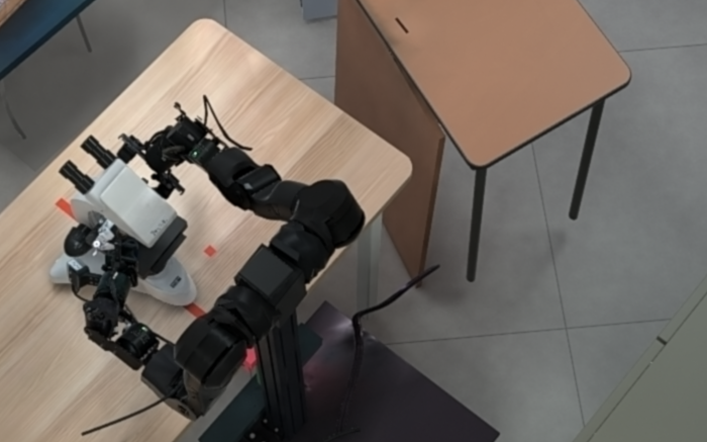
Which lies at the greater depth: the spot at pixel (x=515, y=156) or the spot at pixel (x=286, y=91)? The spot at pixel (x=515, y=156), it's more distant.
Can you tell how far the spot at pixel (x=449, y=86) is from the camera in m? Roughly 3.02 m from the viewpoint.
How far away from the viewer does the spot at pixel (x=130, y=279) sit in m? Its depth is about 2.58 m.
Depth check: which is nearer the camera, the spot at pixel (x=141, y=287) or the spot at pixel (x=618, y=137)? That would be the spot at pixel (x=141, y=287).
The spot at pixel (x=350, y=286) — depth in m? Estimated at 3.65 m.
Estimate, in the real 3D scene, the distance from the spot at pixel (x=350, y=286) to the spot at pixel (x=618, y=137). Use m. 0.85 m
